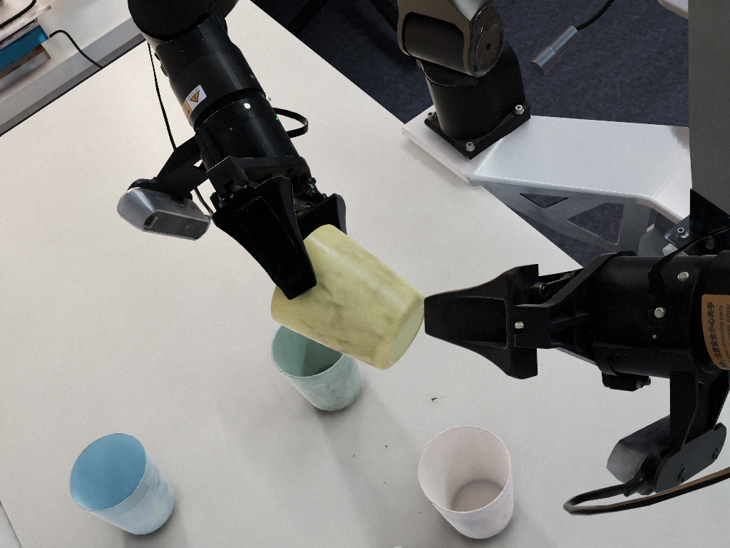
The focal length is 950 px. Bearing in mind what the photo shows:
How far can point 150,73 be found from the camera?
131.5 cm

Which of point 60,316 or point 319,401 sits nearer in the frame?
point 319,401

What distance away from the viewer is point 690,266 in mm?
452

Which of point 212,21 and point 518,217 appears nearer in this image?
point 212,21

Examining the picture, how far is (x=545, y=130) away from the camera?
1061mm

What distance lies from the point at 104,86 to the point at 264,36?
23.6 centimetres

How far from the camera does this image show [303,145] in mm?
1152

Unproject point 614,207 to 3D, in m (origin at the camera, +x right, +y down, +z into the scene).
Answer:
(0.502, -0.134, 1.912)

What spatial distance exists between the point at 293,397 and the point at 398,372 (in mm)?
108

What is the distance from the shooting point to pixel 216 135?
0.642 metres

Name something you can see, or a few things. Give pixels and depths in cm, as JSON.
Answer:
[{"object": "pink cup", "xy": [463, 464], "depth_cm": 82.0}, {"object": "blue cup", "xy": [110, 462], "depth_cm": 89.4}, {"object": "yellow cup", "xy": [342, 304], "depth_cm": 60.1}, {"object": "book", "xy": [24, 66], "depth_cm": 138.6}]

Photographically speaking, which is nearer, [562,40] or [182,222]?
[182,222]

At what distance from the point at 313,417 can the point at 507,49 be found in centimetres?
43.0

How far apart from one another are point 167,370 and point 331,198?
0.401 m

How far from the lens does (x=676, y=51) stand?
2119mm

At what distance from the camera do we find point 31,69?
1.395 m

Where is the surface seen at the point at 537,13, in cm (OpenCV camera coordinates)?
(41.9, -63.0, 231.0)

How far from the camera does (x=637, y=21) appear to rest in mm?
2206
